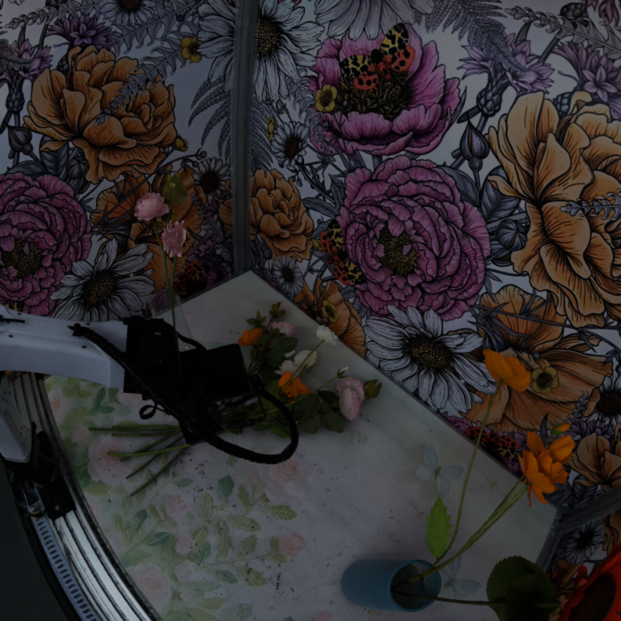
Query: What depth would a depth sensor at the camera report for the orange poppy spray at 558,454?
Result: 20.5 centimeters
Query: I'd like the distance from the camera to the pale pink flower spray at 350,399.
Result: 60.1 centimeters
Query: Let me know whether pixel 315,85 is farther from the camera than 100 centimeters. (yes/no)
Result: no
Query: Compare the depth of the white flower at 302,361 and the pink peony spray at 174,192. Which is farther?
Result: the white flower
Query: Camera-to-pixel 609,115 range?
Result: 21.9 centimeters
